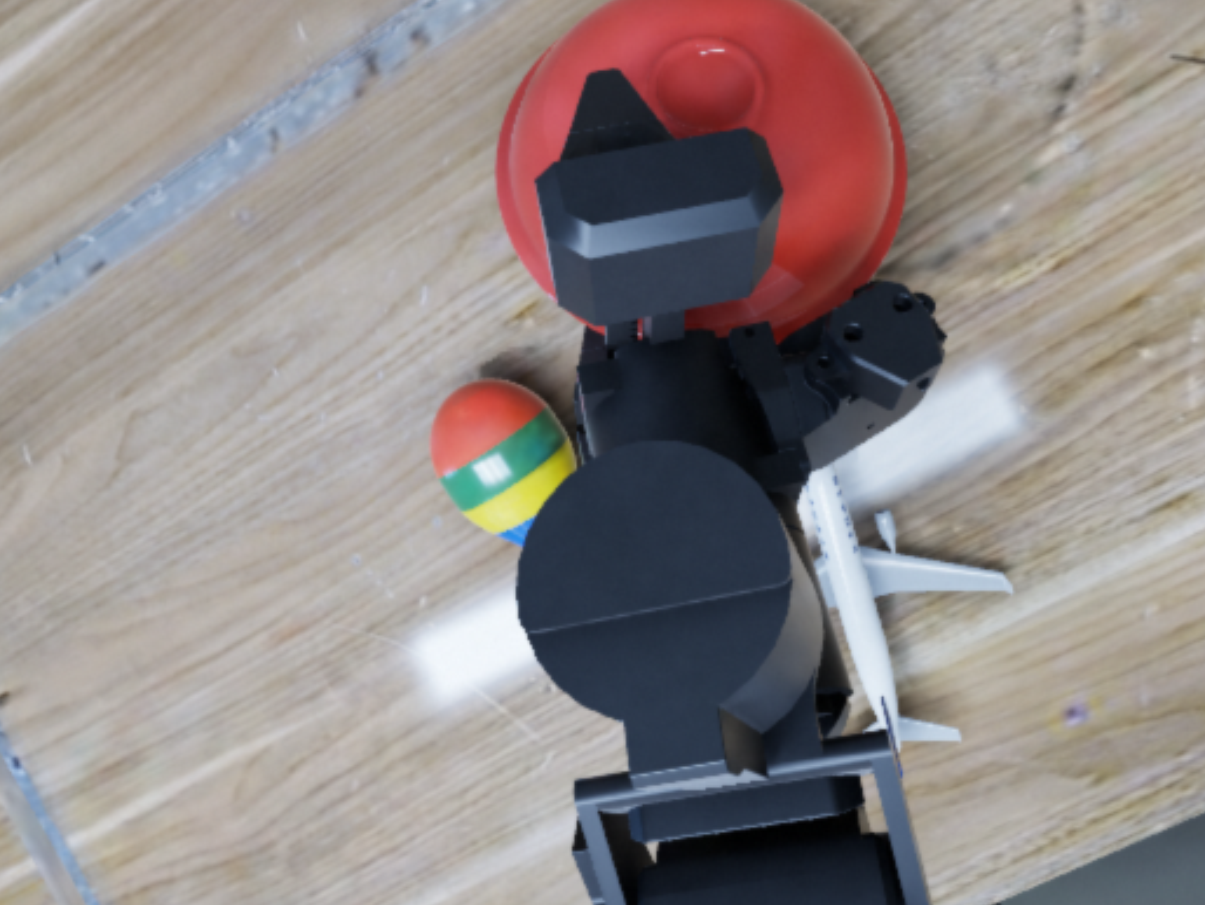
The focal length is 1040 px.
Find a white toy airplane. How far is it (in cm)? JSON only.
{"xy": [845, 573], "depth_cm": 43.6}
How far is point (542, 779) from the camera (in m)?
0.491
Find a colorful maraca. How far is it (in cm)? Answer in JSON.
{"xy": [498, 465], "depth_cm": 42.3}
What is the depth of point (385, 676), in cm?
50.0
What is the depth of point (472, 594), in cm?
48.9
